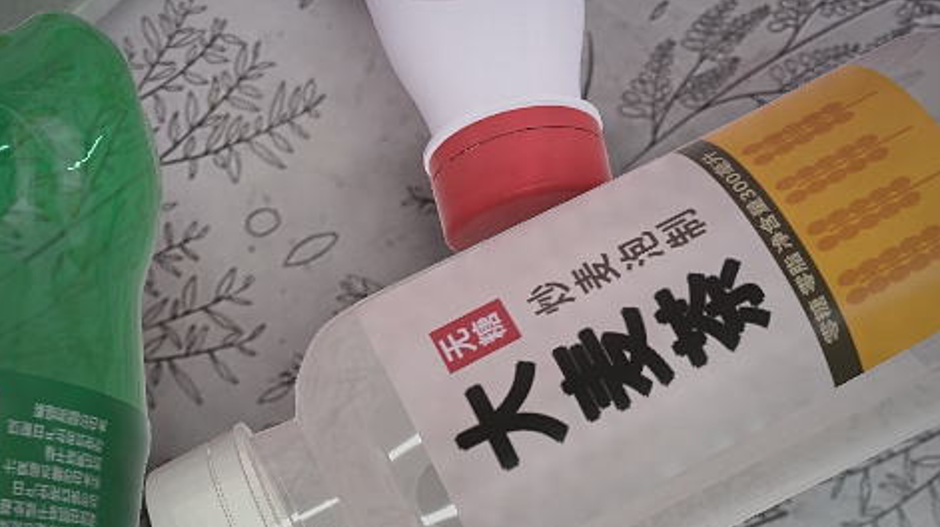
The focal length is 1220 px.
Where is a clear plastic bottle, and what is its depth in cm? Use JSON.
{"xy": [545, 460], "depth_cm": 16.6}
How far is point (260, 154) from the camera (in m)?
0.244
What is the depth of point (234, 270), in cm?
23.7
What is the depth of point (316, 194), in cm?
24.0
